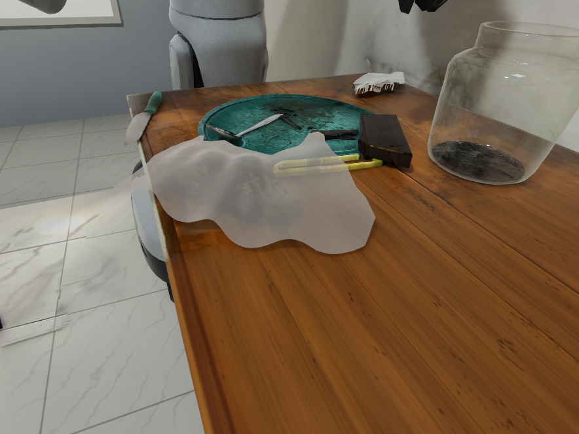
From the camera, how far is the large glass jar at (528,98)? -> Somewhere near 35.0 cm.
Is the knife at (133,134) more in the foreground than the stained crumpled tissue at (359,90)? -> Yes
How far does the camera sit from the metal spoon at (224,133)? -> Its depth is about 43.4 cm.
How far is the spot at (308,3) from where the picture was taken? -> The camera is 114.6 cm from the spot at (308,3).
